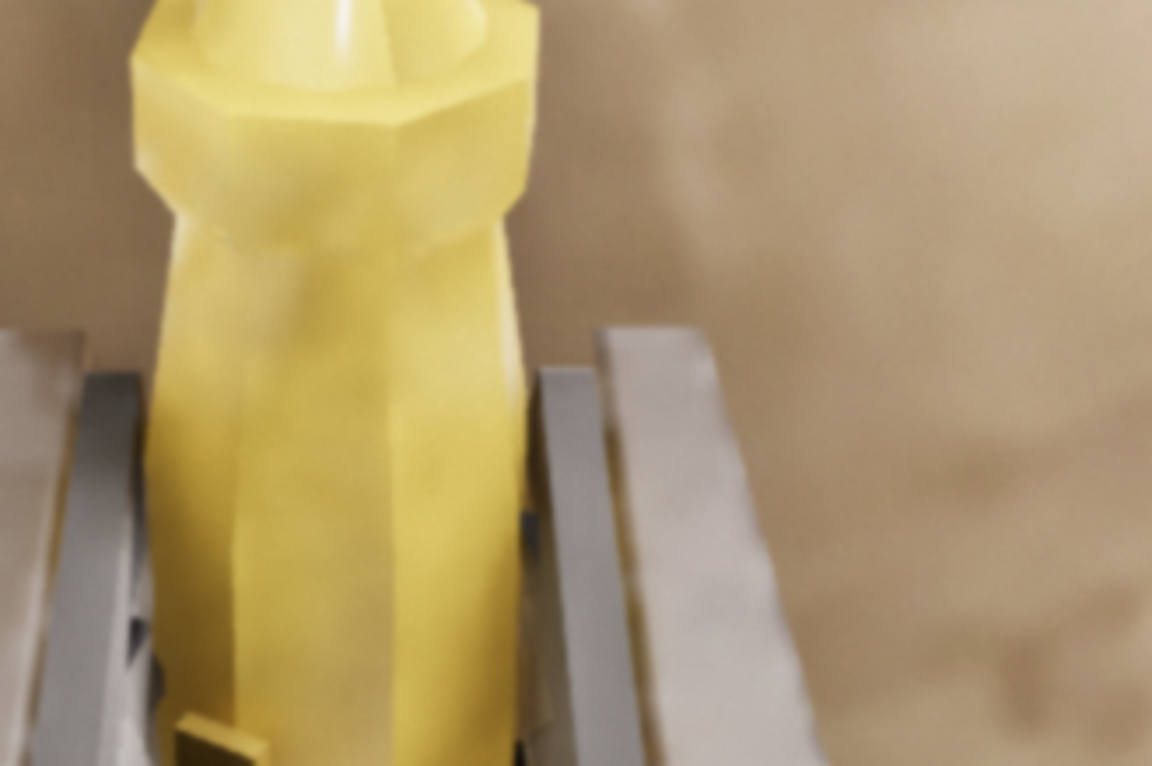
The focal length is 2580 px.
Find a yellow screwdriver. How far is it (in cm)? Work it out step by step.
Location: (351, 162)
Opposite edges: (137, 45), (535, 45)
Apparent size = 535 - 137 = 398 px
Physical size ≈ 1.3 cm
Distance = focal length * physical size / apparent size = 2580 * 1.3 / 398 = 8.4 cm
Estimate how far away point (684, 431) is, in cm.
8.7
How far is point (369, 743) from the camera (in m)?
0.09
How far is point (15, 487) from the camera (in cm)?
8.4
